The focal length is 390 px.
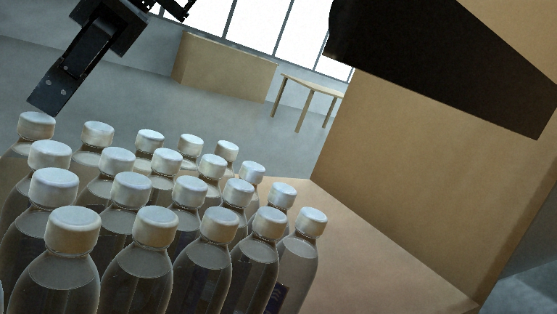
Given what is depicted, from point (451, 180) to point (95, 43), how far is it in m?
0.81

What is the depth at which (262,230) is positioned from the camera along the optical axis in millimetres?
366

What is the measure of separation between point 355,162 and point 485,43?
0.73 metres

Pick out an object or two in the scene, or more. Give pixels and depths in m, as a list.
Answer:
- water bottle [78,290]: 0.259 m
- long black bar [429,66]: 0.355 m

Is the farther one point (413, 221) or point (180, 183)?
point (413, 221)

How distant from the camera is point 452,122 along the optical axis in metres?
0.91

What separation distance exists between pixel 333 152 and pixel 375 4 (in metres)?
0.91

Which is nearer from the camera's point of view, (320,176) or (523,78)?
(523,78)

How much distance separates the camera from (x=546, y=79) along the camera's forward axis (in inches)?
20.96

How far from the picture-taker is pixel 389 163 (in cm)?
102.8

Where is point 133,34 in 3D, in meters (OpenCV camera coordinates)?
(-0.134, -0.113, 0.356)

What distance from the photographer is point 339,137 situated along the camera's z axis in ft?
3.81

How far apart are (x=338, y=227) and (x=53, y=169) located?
2.450 feet

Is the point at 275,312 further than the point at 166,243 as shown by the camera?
Yes

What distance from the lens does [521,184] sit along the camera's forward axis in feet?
2.61

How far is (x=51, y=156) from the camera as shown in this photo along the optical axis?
330mm

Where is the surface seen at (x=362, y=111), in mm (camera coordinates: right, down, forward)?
(243, -130, 1107)

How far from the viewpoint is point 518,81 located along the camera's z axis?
1.578 ft
